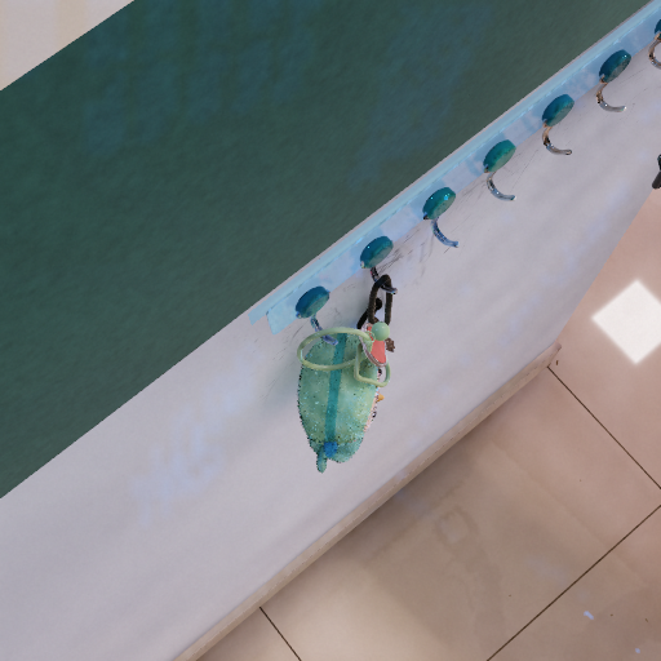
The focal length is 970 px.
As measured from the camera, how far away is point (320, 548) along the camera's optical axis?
4.646 ft

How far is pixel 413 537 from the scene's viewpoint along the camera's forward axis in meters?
1.51

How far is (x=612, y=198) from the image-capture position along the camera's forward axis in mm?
883

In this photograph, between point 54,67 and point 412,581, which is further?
point 412,581

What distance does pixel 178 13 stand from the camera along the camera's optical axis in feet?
0.84

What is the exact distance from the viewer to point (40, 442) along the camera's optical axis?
0.42m

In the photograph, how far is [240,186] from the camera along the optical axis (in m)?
0.36

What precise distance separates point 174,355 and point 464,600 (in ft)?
3.75

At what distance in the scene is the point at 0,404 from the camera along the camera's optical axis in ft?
1.20

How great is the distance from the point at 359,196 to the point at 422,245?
0.466 feet

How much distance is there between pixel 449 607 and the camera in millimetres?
1479

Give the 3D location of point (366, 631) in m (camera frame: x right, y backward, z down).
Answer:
(0.054, -1.471, 0.459)

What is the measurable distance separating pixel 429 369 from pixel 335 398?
0.38 metres

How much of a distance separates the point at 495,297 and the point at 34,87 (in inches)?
26.45

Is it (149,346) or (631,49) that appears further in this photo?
(631,49)

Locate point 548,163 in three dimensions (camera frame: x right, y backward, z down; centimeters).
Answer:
(14.2, -63.2, -10.9)

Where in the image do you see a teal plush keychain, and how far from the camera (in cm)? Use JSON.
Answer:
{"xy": [353, 373], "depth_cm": 56.8}

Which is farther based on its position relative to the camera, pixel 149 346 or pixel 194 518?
pixel 194 518
